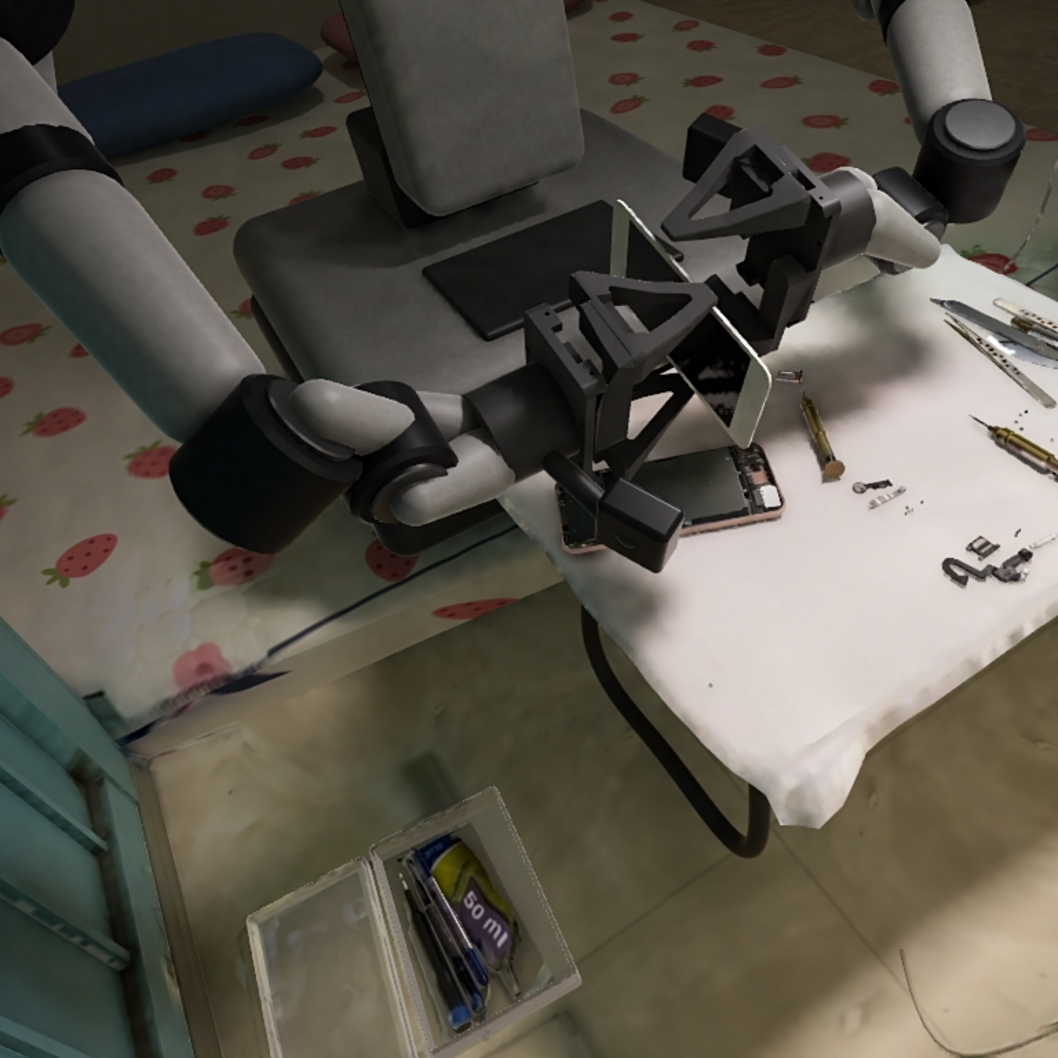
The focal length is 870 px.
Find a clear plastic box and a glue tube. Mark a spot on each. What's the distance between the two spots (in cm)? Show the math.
Clear plastic box: at (338, 980), depth ≈ 66.3 cm
Glue tube: at (489, 925), depth ≈ 66.4 cm
Gap in the image plane ≈ 12.2 cm
Depth gap = 66.4 - 66.3 = 0.1 cm
Distance = √(gap in the image plane² + depth gap²) = √(12.2² + 0.1²) = 12.2 cm
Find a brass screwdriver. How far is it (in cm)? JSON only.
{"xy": [1038, 456], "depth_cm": 61.5}
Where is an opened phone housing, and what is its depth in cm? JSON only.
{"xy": [768, 473], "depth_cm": 64.8}
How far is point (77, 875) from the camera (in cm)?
62.9
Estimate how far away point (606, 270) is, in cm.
76.9
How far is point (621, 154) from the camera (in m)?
0.954
